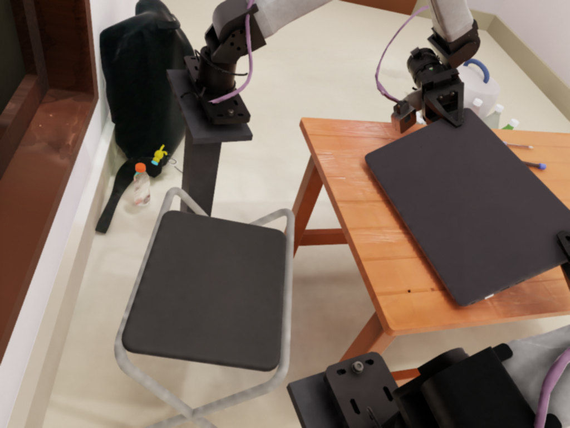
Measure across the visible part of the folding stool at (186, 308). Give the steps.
Physical size ≈ 23.4 cm
Edges: (126, 306), (291, 312)
Size in pixels = √((291 - 126)² + (312 - 306)²) = 165 px
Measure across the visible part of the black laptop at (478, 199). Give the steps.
Physical size ≈ 21.0 cm
Edges: (415, 241), (528, 168)
Size in pixels = √((528 - 415)² + (241 - 168)²) = 135 px
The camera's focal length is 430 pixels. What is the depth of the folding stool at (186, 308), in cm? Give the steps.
Distance from the camera = focal length · physical size / size in pixels = 430 · 23.4 / 165 = 61.0 cm
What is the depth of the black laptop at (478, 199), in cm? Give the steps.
Distance from the camera = focal length · physical size / size in pixels = 430 · 21.0 / 135 = 66.9 cm
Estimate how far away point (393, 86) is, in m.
2.019
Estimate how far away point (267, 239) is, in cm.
72.3
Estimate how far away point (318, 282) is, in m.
1.132
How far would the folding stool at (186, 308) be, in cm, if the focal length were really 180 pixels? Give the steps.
Distance from the camera = focal length · physical size / size in pixels = 180 · 23.4 / 165 = 25.5 cm
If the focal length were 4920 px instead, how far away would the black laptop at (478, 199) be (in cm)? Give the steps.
Distance from the camera = focal length · physical size / size in pixels = 4920 · 21.0 / 135 = 765.3 cm
